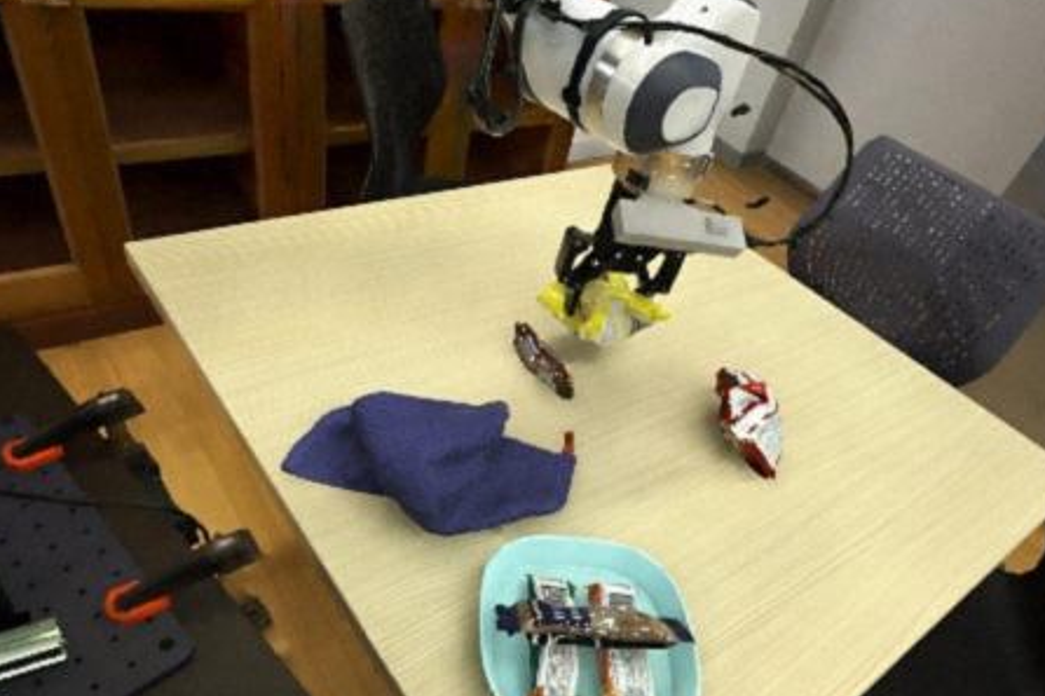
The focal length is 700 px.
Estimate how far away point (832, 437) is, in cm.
87.2
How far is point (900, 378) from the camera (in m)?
0.994
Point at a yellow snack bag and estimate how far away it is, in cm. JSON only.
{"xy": [608, 324], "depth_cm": 79.5}
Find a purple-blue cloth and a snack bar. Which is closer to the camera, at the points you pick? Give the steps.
Purple-blue cloth: pixel (469, 479), depth ≈ 62.2 cm
Snack bar: pixel (593, 626), depth ≈ 55.3 cm
Depths: 55.3 < 62.2
Answer: snack bar
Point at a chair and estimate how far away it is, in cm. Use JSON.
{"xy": [387, 174], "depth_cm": 154.0}
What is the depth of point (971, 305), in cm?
123.0
